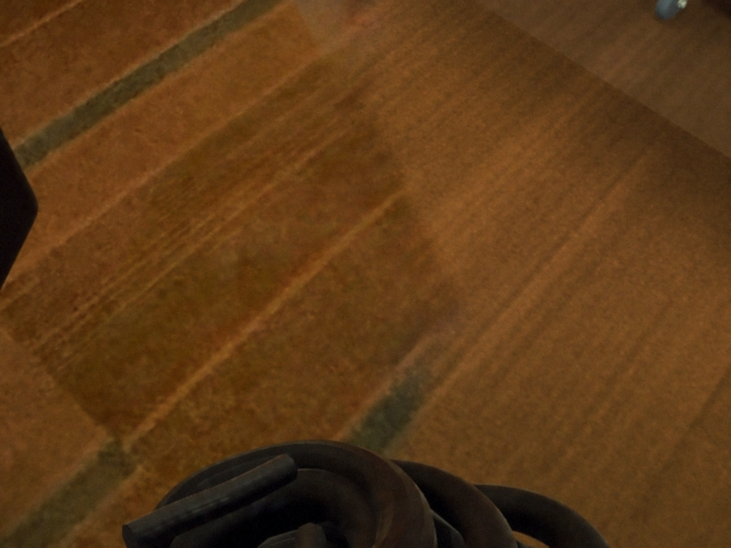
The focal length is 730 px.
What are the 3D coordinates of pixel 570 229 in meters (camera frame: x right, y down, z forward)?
(0.280, -0.061, 1.004)

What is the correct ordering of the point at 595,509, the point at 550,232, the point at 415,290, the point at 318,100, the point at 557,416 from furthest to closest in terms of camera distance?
the point at 318,100 → the point at 550,232 → the point at 415,290 → the point at 557,416 → the point at 595,509

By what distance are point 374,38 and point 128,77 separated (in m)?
0.38

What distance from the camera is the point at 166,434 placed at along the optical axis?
81.6cm

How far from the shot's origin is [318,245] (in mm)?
959

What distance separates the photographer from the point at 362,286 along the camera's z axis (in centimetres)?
93.3

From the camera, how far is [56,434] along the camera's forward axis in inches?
31.78

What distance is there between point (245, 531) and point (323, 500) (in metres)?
0.02

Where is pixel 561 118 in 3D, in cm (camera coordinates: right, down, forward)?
(29.6, -23.6, 110.9)

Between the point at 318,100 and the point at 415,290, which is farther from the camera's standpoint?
the point at 318,100

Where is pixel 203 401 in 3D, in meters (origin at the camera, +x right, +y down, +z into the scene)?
(-0.185, 0.146, 0.839)

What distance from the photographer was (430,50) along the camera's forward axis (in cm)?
116.1

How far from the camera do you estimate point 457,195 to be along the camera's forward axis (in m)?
1.02

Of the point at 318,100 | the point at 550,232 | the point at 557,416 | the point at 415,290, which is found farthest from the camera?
the point at 318,100

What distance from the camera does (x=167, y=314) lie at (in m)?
0.89

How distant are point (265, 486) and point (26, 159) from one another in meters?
0.99

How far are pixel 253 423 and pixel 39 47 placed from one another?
0.68 metres

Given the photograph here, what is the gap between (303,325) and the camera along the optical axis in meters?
0.90

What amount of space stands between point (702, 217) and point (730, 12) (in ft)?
1.53

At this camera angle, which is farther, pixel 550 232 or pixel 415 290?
pixel 550 232

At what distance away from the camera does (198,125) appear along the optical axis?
104.6cm

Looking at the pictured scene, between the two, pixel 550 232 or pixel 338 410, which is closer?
pixel 338 410

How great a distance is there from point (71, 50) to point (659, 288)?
91.2 cm
